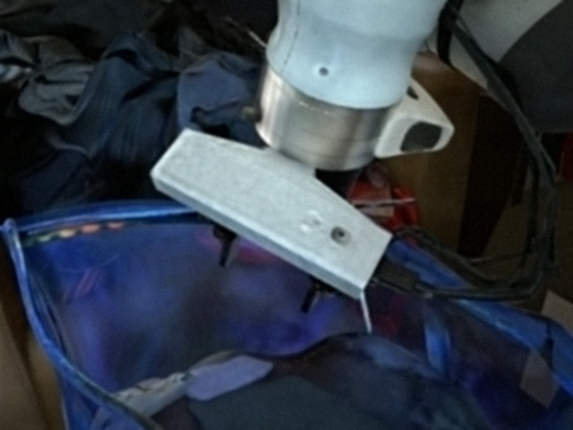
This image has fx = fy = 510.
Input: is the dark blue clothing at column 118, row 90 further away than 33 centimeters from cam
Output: Yes.
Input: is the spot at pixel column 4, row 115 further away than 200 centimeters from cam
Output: No.
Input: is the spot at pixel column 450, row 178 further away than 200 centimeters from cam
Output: No.
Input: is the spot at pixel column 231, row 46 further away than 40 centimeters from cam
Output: Yes.
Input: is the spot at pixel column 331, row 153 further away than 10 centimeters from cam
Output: Yes.
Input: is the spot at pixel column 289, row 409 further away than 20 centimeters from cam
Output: Yes.
